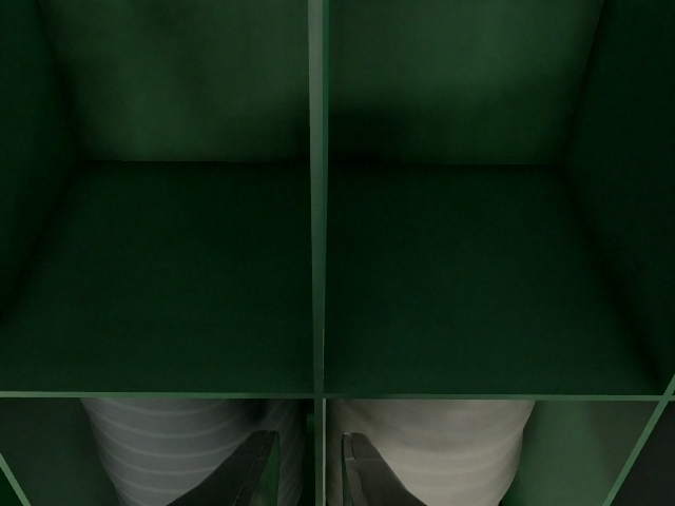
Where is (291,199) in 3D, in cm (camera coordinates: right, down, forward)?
(-1.1, -1.2, 15.4)

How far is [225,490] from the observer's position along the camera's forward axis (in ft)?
0.339

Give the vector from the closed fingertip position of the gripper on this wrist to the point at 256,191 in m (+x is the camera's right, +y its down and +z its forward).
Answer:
(-0.013, -0.051, 0.017)

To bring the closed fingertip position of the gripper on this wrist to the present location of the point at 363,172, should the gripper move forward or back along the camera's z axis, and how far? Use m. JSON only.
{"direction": "forward", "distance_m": 0.023}

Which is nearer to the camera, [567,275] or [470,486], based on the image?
[567,275]

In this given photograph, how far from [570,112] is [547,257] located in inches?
1.54

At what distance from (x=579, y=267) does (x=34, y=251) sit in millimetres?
113

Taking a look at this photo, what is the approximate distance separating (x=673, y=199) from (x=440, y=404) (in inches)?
2.37

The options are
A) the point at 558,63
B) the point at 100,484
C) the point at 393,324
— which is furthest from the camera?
the point at 100,484

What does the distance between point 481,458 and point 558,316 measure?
0.145 feet

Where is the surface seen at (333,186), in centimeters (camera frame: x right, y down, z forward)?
(-0.1, -1.6, 15.8)

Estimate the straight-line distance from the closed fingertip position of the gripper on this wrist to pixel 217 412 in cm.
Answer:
2.1

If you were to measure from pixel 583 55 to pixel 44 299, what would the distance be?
4.89 inches

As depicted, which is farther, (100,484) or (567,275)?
(100,484)

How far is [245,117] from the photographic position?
0.157 meters

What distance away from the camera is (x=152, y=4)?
140mm

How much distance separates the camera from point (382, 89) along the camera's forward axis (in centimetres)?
15.2

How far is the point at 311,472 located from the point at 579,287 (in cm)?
12.6

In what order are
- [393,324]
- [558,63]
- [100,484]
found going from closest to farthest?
[393,324], [558,63], [100,484]

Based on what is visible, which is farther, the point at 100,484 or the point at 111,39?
the point at 100,484

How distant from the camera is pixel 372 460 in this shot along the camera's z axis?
12.2 centimetres

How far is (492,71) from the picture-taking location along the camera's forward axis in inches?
5.89

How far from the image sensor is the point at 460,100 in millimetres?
154

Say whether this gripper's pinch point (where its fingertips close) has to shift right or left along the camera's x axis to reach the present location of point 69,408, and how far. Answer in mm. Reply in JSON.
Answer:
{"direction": "left", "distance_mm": 57}

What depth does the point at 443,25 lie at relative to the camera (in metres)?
0.143

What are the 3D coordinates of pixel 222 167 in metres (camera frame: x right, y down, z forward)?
(-0.028, -0.021, 0.164)

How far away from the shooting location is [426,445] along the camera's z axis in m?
0.149
